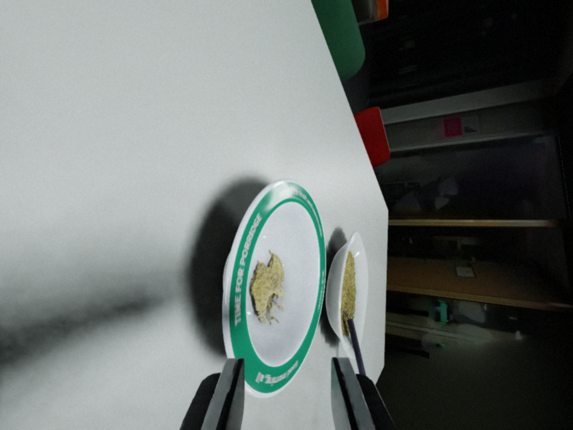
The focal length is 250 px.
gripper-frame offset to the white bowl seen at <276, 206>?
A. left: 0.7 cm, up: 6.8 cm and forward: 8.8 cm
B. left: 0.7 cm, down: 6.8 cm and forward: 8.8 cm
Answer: A
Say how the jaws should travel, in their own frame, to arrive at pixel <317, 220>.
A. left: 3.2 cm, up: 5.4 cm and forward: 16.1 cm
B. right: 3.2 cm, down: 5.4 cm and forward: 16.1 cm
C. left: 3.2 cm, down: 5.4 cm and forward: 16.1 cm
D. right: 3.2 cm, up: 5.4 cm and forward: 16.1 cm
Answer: D
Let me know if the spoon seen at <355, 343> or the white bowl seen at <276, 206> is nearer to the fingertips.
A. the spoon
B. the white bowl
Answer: B
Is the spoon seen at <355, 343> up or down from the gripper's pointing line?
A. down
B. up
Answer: A
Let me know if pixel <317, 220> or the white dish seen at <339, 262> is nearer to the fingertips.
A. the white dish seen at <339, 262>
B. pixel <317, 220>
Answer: B
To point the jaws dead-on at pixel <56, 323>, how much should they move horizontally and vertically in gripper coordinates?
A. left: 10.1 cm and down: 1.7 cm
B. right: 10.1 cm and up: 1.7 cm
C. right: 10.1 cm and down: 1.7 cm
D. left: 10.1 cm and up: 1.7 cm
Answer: D
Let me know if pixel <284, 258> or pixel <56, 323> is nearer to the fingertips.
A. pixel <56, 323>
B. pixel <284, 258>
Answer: A
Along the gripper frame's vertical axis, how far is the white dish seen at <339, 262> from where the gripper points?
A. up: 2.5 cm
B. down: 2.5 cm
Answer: B
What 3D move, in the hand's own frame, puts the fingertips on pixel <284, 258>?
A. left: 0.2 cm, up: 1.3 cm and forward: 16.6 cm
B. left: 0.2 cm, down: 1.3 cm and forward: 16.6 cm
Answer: A
